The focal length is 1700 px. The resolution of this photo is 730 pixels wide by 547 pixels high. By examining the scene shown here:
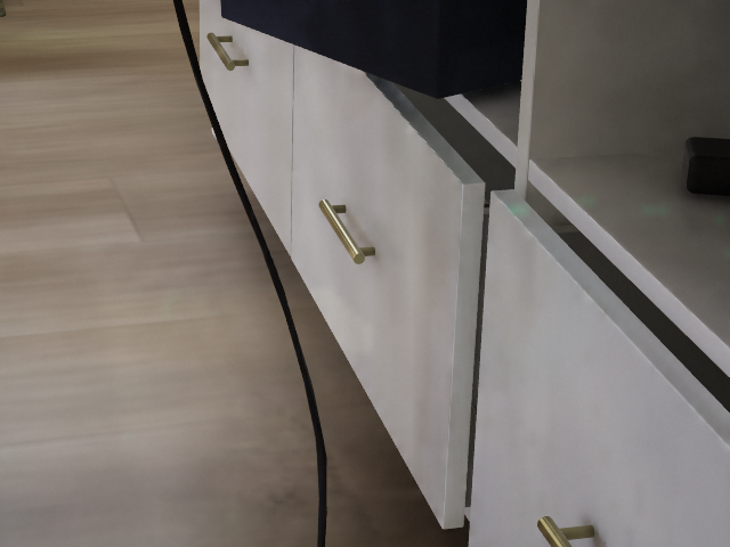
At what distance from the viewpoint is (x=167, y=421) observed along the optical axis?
5.234ft

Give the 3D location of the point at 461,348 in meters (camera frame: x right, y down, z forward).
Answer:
(0.066, 0.051, 1.163)

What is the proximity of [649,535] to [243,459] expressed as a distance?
0.699 m

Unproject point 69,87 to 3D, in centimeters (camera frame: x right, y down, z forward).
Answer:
(-44.6, -28.1, 257.0)

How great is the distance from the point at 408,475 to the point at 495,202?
48.6 cm

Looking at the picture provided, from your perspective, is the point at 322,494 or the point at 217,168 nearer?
the point at 322,494

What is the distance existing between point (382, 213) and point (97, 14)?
177.5 cm

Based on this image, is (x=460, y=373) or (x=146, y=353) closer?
(x=460, y=373)

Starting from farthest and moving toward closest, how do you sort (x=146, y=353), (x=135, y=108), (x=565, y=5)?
(x=135, y=108) > (x=146, y=353) > (x=565, y=5)

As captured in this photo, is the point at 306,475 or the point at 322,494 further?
the point at 306,475

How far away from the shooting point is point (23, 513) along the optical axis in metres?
1.435

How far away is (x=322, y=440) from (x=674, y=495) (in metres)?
0.236

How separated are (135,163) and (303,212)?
2.345ft

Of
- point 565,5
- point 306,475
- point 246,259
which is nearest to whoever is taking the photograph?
point 565,5

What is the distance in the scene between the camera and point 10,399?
1626mm

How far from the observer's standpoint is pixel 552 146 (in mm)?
1095

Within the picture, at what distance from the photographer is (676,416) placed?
2.751ft

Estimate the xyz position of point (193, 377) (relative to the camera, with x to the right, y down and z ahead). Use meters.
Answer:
(-0.169, 0.103, 1.680)

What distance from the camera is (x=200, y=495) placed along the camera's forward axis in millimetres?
1472

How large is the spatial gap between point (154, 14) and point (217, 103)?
99.3cm

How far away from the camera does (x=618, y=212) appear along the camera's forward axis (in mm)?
1009

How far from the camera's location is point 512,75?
1220 mm

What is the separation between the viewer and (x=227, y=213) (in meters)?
2.100
